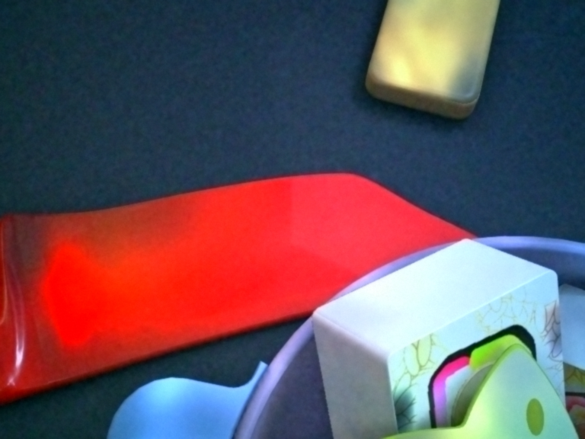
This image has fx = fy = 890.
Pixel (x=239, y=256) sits 8.8 inches from the camera.
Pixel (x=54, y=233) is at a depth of 8.8 inches.
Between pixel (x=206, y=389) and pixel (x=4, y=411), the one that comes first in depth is pixel (x=206, y=389).
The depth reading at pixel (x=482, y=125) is 9.9 inches.
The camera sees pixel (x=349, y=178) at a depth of 9.3 inches.
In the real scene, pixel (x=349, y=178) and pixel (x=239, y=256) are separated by 1.5 inches, point to point.
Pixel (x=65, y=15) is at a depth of 10.2 inches.
